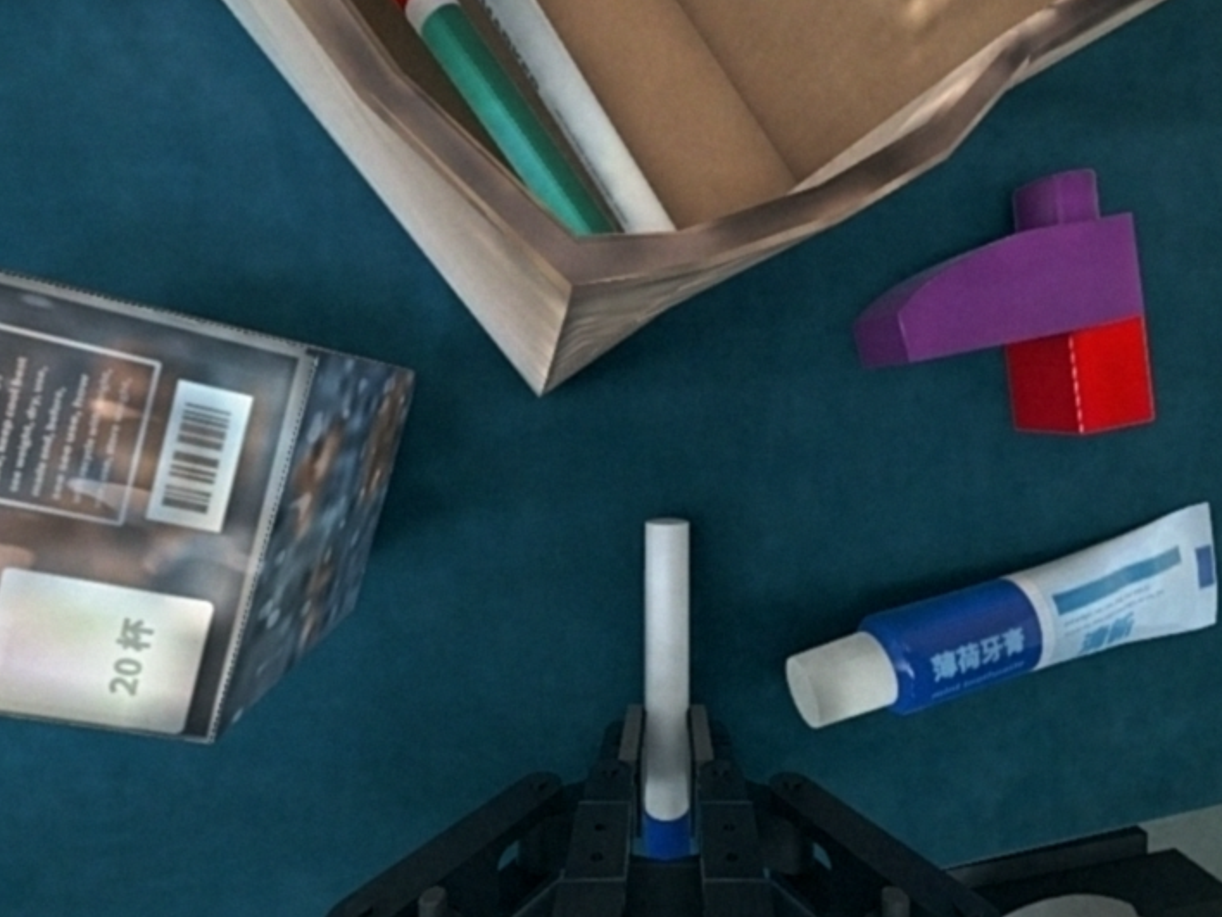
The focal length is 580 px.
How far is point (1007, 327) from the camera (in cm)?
19.8
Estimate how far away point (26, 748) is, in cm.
18.2
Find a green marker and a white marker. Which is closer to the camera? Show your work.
Green marker: pixel (451, 47), depth ≈ 16.8 cm
White marker: pixel (668, 807), depth ≈ 18.9 cm
Compare the depths: 16.8 < 18.9
Closer to the camera: green marker
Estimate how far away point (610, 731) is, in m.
0.188
